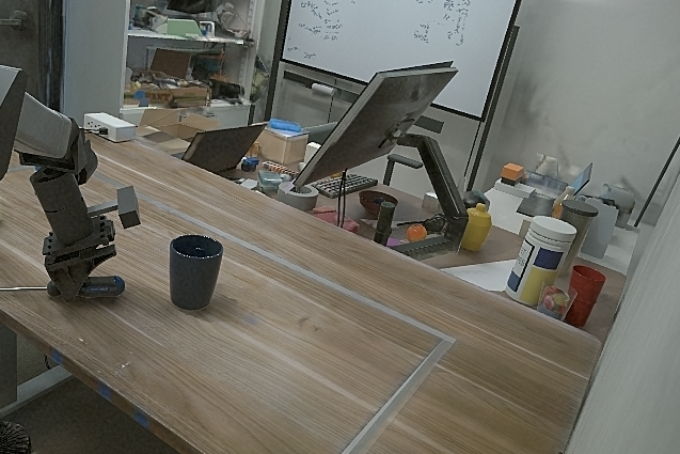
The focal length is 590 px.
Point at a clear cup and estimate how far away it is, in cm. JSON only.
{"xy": [557, 302], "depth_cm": 136.2}
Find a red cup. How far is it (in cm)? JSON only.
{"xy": [587, 291], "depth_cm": 138.1}
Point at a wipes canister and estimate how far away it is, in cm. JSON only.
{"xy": [522, 287], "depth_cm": 147.2}
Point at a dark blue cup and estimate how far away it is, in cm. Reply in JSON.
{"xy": [202, 255], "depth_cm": 99.4}
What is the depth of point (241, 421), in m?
0.753
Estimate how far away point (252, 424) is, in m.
0.752
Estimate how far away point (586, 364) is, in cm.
104.0
